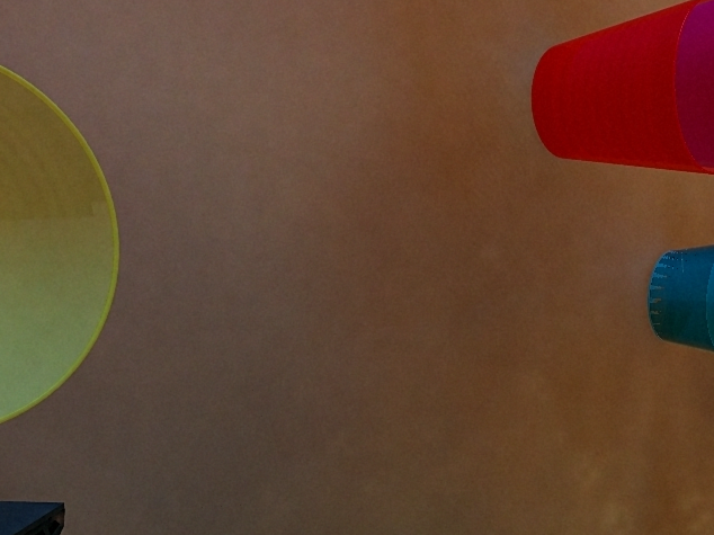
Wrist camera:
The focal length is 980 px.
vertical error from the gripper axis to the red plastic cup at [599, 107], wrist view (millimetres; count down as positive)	-62
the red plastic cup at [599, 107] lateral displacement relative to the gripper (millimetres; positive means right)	148
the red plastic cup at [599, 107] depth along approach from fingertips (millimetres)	248
